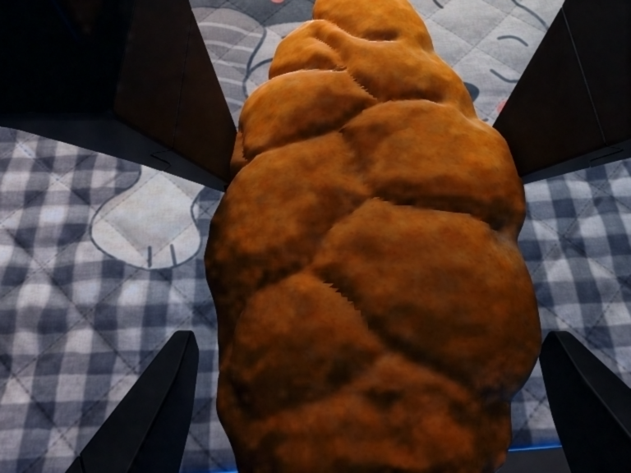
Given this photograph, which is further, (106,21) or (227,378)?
(227,378)

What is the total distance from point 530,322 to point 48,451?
181 mm

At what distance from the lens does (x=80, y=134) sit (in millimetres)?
77

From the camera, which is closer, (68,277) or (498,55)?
(68,277)

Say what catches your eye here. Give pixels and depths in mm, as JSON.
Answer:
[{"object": "orange braided bread", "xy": [353, 346], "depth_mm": 95}]

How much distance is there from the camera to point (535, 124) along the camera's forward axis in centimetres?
11.1

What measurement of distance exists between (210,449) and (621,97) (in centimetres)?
17.3

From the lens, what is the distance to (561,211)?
21.9 centimetres

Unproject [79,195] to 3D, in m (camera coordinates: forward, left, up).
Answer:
(0.221, 0.113, 0.020)

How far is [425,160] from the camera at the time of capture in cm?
11.3

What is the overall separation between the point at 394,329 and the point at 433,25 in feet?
0.741

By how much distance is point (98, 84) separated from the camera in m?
0.070

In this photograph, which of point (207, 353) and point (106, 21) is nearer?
point (106, 21)

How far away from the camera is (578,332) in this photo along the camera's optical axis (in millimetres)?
197

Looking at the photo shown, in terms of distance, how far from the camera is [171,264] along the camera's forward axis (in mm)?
207

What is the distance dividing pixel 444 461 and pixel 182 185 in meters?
0.179

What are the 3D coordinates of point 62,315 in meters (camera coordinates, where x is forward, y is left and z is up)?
(0.198, 0.108, -0.034)

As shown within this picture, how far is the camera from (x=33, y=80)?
70mm
